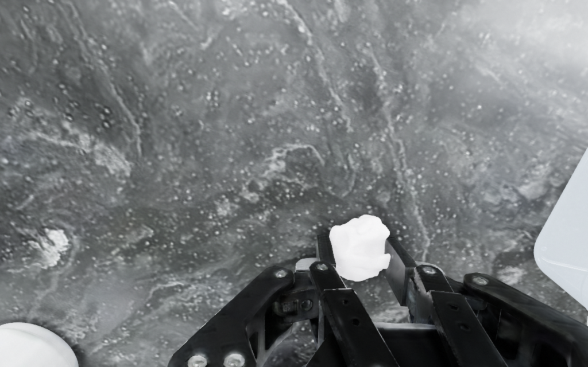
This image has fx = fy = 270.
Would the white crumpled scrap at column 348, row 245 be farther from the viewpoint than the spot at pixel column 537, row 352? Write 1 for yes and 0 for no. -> 1
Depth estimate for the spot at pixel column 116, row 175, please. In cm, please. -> Somewhere near 15.8 centimeters.
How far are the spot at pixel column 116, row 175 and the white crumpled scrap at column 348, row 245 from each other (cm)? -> About 13.8 centimeters, straight-line.
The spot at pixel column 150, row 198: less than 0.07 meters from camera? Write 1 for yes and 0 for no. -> 0
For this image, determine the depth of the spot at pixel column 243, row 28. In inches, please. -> 5.3 inches.
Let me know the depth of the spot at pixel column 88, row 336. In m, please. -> About 0.194 meters.
